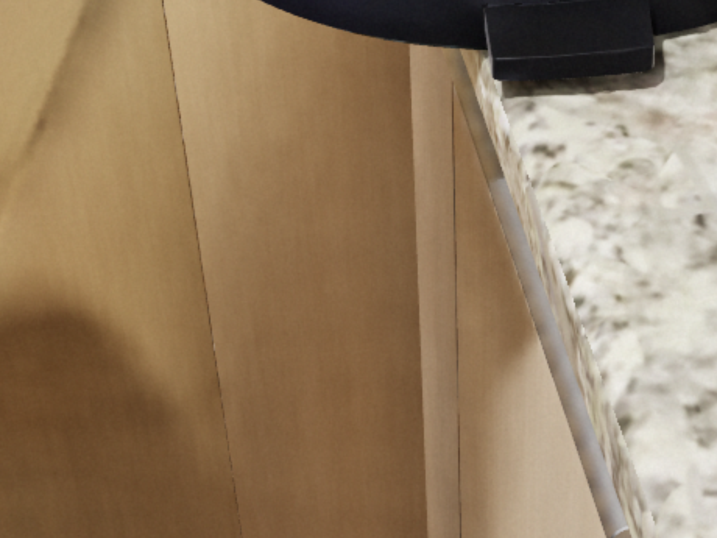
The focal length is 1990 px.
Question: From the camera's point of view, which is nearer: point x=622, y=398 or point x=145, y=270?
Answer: Looking at point x=622, y=398 and point x=145, y=270, what sits nearer the lens is point x=622, y=398.

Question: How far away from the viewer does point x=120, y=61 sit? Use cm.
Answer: The depth at point x=120, y=61 is 89.7 cm.

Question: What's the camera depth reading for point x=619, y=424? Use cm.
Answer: The range from the camera to point x=619, y=424 is 41.5 cm.

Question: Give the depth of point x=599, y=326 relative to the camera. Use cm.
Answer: The camera is separated from point x=599, y=326 by 43.2 cm.

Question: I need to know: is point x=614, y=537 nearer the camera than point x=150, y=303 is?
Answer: Yes

